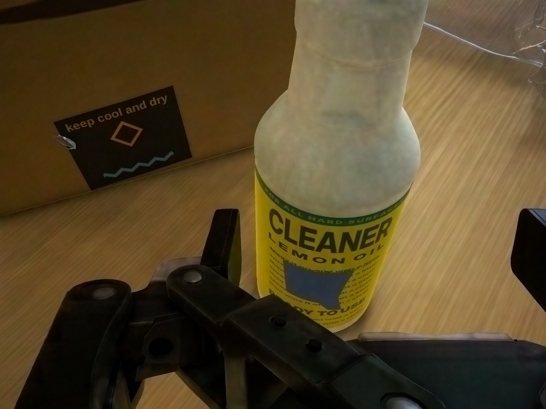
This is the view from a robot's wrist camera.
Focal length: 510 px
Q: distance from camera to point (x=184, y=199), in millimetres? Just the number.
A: 332
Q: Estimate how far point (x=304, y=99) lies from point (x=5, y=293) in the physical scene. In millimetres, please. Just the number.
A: 216
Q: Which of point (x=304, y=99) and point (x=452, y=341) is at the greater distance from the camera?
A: point (x=304, y=99)
